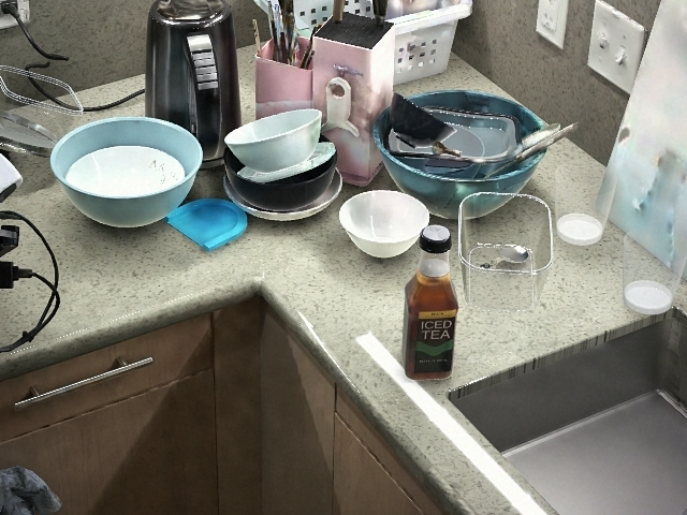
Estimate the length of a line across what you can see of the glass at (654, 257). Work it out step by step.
Actual size ≈ 12.5 cm
Edge pixels: (654, 225), (654, 315)
Size in pixels = 315 - 225 = 90 px
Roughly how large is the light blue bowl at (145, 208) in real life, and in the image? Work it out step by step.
Actual size ≈ 20.5 cm
Edge pixels: (52, 172), (196, 172)
Size in pixels = 196 - 52 = 144 px
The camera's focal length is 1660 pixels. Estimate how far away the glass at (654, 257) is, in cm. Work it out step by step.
Distance = focal length × actual size / size in pixels = 1660 × 12.5 / 90 = 230.6 cm
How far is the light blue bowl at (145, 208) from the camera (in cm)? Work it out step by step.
Distance = focal length × actual size / size in pixels = 1660 × 20.5 / 144 = 236.3 cm
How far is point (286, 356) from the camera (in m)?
2.385
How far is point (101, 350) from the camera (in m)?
2.302
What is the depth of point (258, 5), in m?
2.853
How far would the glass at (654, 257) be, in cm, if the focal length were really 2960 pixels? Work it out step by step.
Distance = focal length × actual size / size in pixels = 2960 × 12.5 / 90 = 411.1 cm
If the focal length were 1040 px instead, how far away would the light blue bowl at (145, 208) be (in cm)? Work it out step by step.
Distance = focal length × actual size / size in pixels = 1040 × 20.5 / 144 = 148.1 cm
